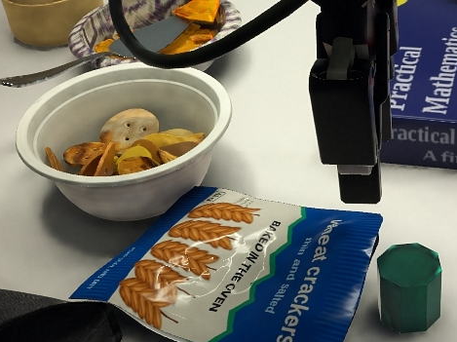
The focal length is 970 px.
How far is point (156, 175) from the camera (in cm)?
64.2
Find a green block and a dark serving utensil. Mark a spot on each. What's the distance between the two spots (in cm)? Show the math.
Green block: pixel (416, 305), depth ≈ 58.1 cm
Dark serving utensil: pixel (24, 79), depth ≈ 74.8 cm
Difference in the image plane ≈ 32.5 cm
Depth difference = 74.8 - 58.1 = 16.7 cm
Total distance = √(difference in the image plane² + depth difference²) = √(32.5² + 16.7²) = 36.5 cm
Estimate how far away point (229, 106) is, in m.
0.696
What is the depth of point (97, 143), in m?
0.746
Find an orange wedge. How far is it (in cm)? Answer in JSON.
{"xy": [205, 10], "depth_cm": 87.1}
